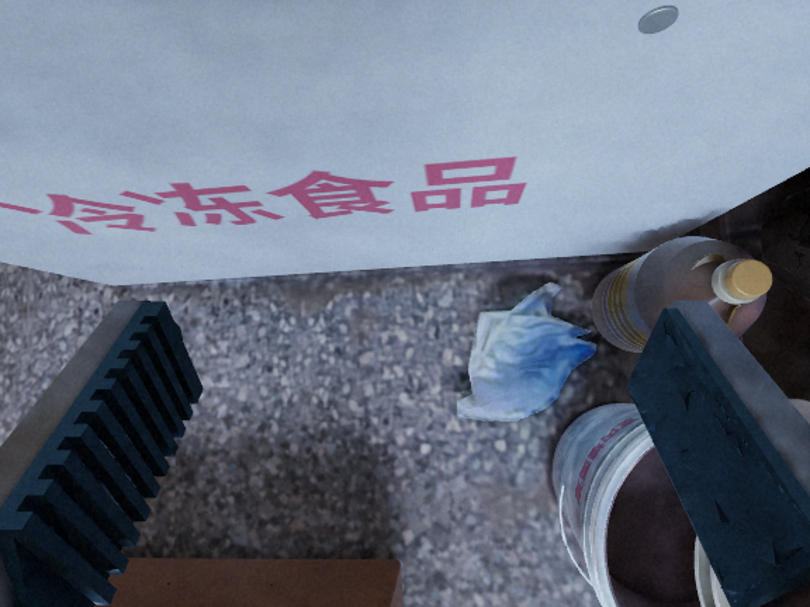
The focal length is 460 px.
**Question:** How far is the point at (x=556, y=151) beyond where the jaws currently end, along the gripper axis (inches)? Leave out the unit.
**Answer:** 12.8

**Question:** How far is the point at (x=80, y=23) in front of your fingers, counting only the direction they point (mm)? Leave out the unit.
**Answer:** 200

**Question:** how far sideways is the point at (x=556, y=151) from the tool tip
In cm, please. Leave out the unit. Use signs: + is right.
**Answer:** 12.8

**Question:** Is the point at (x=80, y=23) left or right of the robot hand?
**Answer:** left

